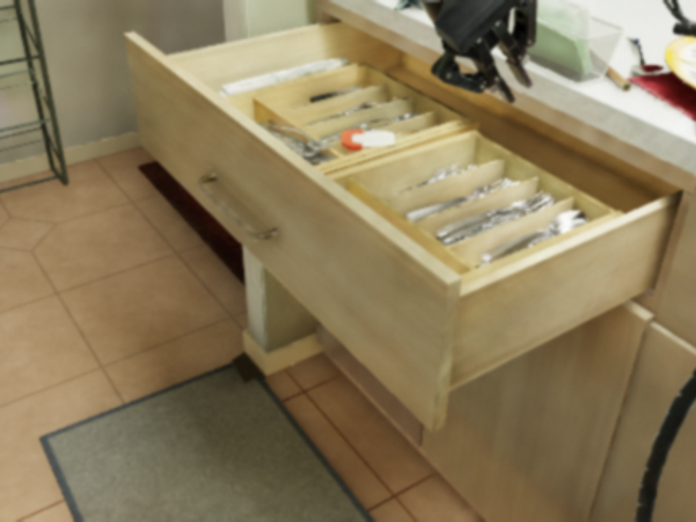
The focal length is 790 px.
The clear plastic bin at <551, 53> is at a depth of 99.1 centimeters.
The fork at <475, 225> is at a depth of 102.1 centimeters.
The point at <546, 176> is at a depth of 108.3 centimeters.
The point at <537, 216> is at a depth of 102.4 centimeters.
The point at <408, 447> is at a depth of 169.1 centimeters.
The point at <457, 302> is at a depth of 74.7 centimeters.
